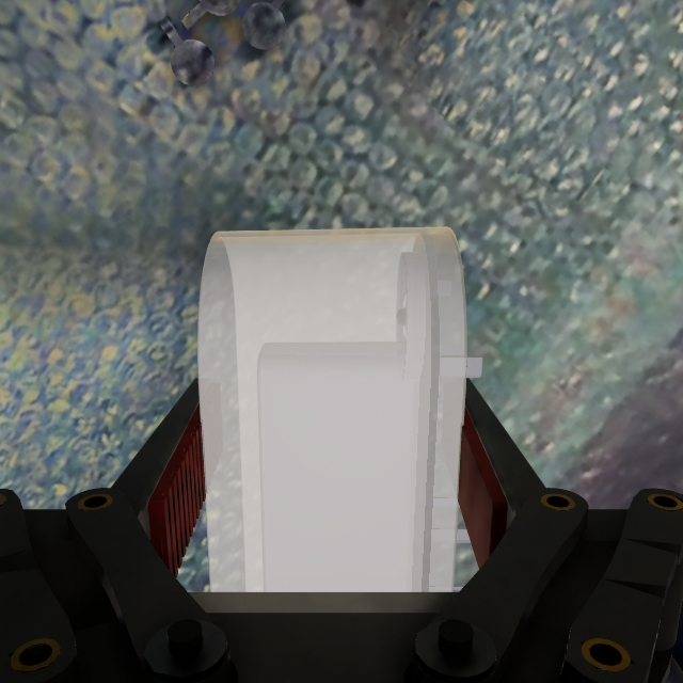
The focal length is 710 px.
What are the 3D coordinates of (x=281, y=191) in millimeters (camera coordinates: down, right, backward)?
(-58, -23, -272)

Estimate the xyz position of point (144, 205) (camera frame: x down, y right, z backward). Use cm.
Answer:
(-5.2, -7.6, -27.2)

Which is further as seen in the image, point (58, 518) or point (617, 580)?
point (58, 518)

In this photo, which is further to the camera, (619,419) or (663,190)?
(619,419)

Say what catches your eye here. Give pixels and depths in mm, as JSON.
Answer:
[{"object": "white tank", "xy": [380, 425], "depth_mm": 176}]

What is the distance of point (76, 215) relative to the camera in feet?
0.89

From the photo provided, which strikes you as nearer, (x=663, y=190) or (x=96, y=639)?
(x=96, y=639)

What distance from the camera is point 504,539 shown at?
117 millimetres

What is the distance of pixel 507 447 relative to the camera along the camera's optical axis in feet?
0.53

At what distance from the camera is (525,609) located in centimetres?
10.1

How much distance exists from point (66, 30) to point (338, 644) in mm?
236

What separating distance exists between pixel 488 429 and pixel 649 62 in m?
0.18

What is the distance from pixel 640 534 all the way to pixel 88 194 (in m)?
0.23

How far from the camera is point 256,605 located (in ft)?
0.35

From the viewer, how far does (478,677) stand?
8.7cm

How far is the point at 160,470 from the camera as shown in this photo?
0.15 m

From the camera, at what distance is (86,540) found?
117mm

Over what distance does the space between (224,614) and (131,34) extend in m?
0.22
